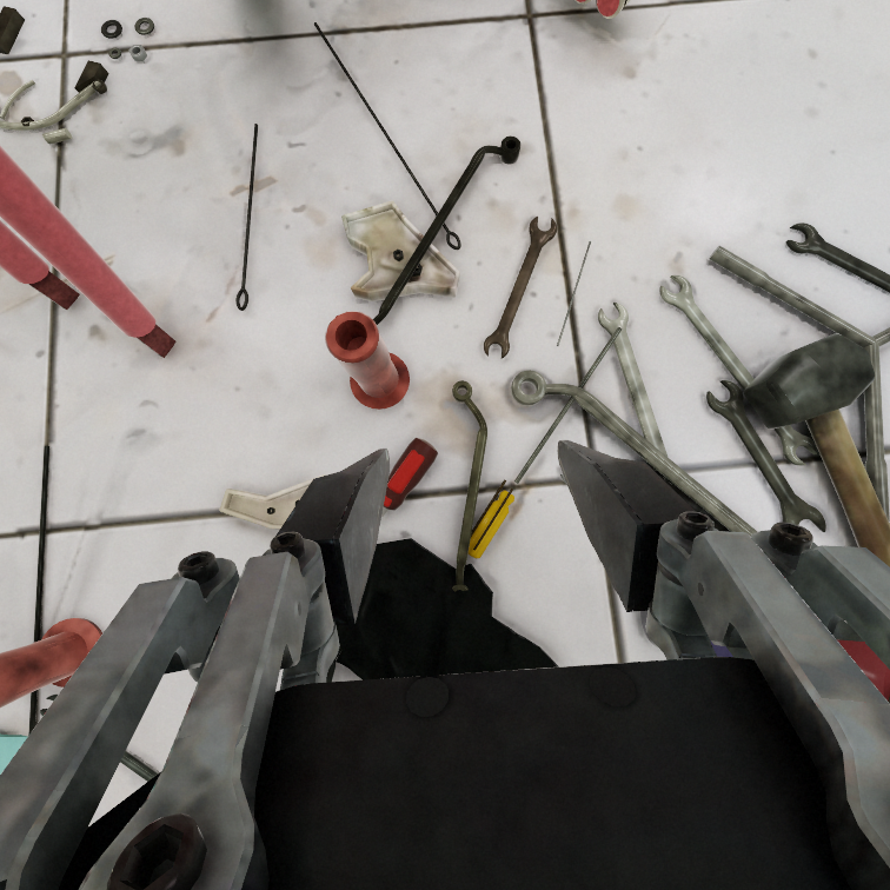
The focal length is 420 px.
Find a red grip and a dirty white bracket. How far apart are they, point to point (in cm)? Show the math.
Red grip: at (369, 362), depth: about 23.1 cm
Dirty white bracket: at (391, 245), depth: about 31.5 cm
Gap in the image plane: about 10.2 cm
Depth gap = 31.5 - 23.1 = 8.4 cm
Straight-line distance = sqrt(gap in the image plane^2 + depth gap^2) = sqrt(10.2^2 + 8.4^2) = 13.2 cm
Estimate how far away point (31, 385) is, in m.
0.310
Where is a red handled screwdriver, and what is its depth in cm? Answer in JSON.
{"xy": [413, 462], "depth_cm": 27.9}
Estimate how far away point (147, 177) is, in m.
0.333
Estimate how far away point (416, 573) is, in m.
0.279
